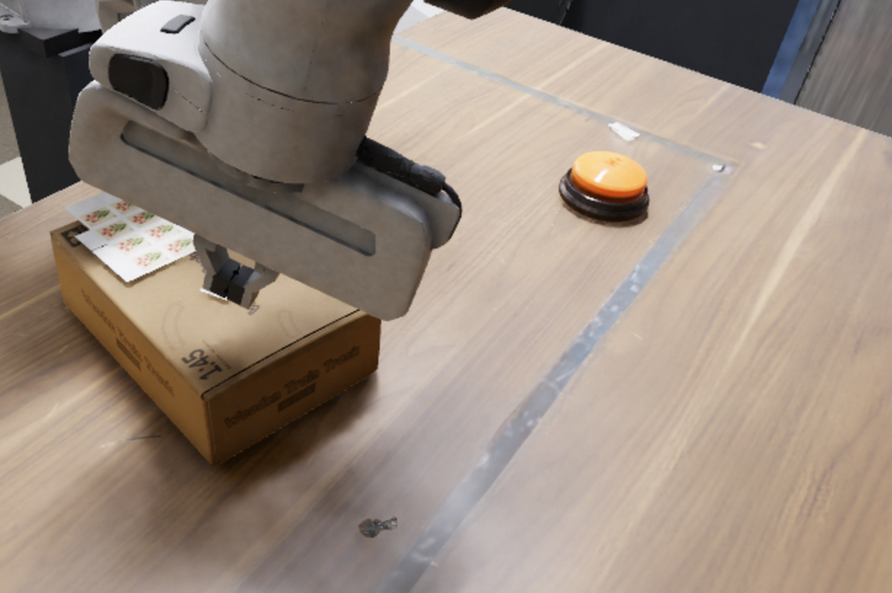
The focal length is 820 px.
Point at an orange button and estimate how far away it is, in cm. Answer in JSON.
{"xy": [622, 195], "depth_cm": 76.8}
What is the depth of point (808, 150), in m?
0.933
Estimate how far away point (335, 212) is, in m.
0.408
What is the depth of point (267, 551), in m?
0.482
